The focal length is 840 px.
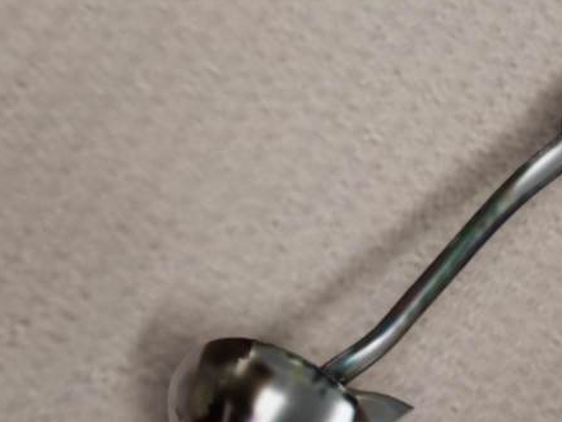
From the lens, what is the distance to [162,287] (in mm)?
268

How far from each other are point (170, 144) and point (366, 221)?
6.8 cm

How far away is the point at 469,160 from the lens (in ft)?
0.956

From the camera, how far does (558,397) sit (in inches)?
11.80

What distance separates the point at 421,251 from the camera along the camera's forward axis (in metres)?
0.287

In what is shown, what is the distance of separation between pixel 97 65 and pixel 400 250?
11.2 centimetres

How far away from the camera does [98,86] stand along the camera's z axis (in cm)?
26.4

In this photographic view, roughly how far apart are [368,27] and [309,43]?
0.021 m

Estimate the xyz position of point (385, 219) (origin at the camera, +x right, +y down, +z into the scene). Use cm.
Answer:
(3.6, 0.3, 28.4)

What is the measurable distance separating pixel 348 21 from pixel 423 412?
13.5 cm

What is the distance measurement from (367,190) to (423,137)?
2.7cm

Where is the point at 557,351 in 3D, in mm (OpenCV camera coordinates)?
(103, 52, 300)

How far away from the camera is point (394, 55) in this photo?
285 mm

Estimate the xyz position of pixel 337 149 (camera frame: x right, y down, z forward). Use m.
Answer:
(0.019, -0.020, 0.281)

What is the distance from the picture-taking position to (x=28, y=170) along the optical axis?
26.0 cm

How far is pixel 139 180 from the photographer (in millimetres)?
266

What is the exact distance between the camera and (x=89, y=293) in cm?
26.3
